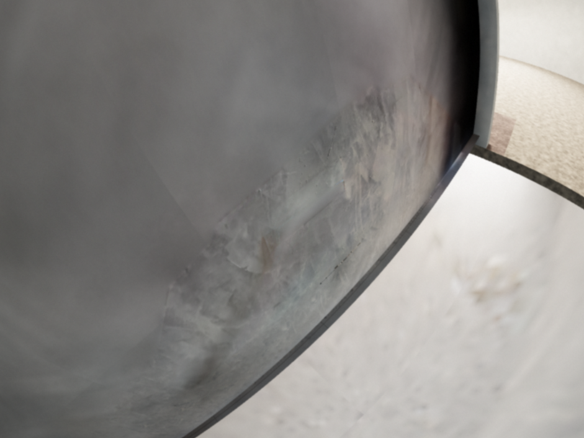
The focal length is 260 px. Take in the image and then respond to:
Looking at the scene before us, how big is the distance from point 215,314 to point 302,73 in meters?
0.552

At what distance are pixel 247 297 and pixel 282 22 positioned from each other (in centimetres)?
60.0

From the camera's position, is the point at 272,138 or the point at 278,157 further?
the point at 278,157

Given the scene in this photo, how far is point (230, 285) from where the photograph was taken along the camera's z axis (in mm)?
550

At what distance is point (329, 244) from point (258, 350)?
16.58 inches

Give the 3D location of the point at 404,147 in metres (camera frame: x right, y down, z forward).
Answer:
(0.408, -0.257, 0.846)

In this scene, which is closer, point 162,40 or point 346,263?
point 162,40

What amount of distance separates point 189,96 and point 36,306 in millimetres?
428

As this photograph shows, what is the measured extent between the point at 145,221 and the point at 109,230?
61 mm

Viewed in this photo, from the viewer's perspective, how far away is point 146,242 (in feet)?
1.230

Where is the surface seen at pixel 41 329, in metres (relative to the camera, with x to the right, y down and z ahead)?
(-0.441, 0.192, 0.267)

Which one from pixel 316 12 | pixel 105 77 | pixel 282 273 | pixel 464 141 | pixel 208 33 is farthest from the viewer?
pixel 464 141

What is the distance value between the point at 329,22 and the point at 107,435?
4.146 feet

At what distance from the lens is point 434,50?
0.728m

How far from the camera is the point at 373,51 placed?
0.533 meters

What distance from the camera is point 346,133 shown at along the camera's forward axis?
1.955ft

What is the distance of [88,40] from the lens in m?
0.193

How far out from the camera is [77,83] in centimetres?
21.1

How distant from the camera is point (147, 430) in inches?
22.14

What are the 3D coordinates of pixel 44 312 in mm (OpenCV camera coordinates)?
(-416, 156, 269)

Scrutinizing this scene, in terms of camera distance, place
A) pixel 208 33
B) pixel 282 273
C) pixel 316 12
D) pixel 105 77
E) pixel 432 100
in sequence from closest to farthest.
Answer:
1. pixel 105 77
2. pixel 208 33
3. pixel 316 12
4. pixel 282 273
5. pixel 432 100

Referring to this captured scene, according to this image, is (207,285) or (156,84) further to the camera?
(207,285)

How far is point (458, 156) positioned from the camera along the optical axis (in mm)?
1446
